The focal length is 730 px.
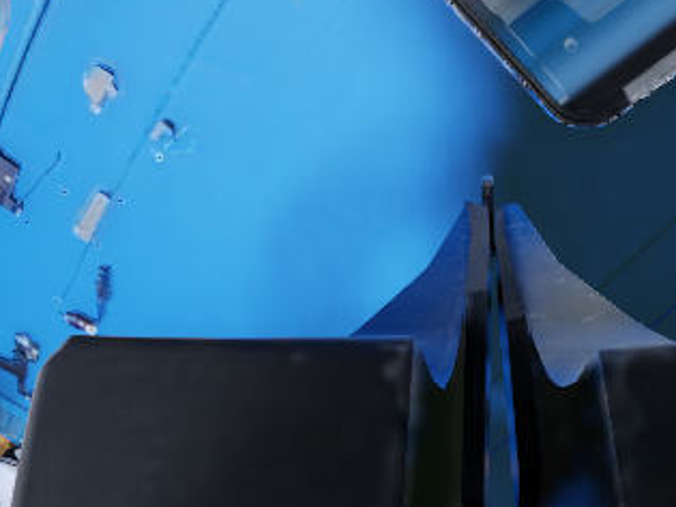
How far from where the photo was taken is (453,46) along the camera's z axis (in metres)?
0.148

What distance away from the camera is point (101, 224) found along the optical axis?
194 millimetres

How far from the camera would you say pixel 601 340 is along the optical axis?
7.5 cm

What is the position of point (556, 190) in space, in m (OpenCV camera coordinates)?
(0.051, -0.015, 0.166)

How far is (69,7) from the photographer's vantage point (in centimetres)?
15.5

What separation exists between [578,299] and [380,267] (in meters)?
0.100

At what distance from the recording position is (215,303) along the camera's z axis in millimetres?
204

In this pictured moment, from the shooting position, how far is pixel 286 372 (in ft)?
0.115

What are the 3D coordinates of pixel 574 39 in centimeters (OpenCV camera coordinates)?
(4.8, -4.4, 14.0)

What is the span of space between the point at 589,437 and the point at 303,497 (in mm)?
18

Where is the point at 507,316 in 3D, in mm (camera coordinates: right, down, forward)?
(21, 8, 89)

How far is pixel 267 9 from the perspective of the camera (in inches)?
5.90

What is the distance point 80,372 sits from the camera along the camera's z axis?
0.121 ft

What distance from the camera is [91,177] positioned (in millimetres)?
184
